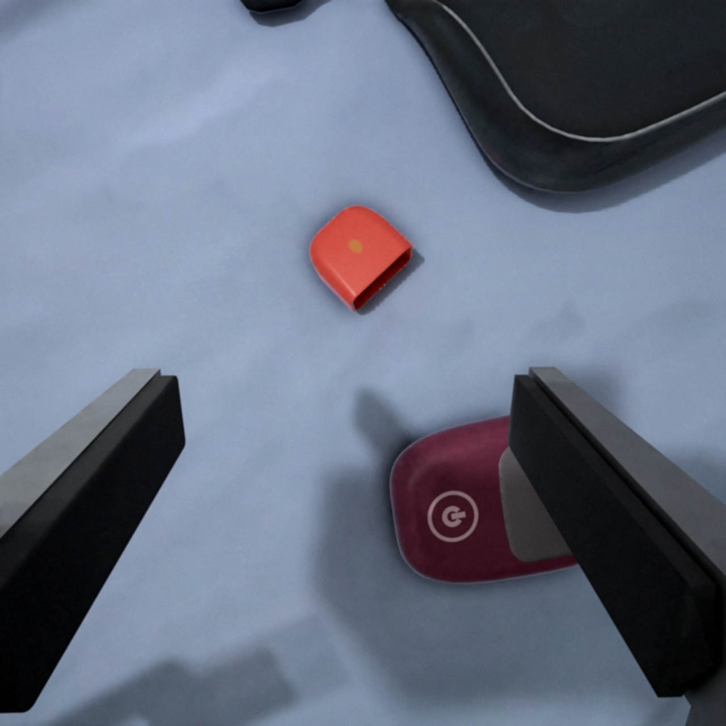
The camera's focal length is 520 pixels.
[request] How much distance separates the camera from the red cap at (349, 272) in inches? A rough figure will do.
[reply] 6 inches
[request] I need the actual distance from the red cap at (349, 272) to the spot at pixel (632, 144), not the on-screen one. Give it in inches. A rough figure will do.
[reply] 3 inches
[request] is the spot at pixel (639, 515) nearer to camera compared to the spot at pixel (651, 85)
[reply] Yes
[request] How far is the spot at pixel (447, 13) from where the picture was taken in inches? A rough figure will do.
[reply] 6 inches
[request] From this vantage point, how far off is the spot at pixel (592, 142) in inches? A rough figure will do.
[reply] 6 inches
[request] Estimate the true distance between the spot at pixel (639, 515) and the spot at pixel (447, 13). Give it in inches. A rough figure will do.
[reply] 6 inches
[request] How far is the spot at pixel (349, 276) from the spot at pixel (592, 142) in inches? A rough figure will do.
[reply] 3 inches
